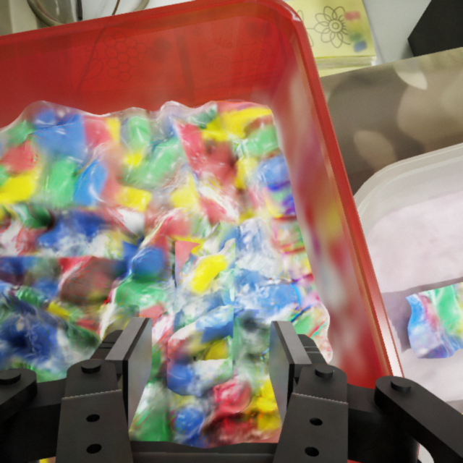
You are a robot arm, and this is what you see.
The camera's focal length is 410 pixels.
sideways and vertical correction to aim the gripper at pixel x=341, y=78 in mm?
74 millimetres right and 116 millimetres up

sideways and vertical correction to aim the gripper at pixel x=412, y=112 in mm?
113 millimetres right and 96 millimetres up

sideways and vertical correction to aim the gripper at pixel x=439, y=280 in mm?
107 millimetres right and 13 millimetres up

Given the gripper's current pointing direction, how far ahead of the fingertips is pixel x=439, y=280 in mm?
44 millimetres

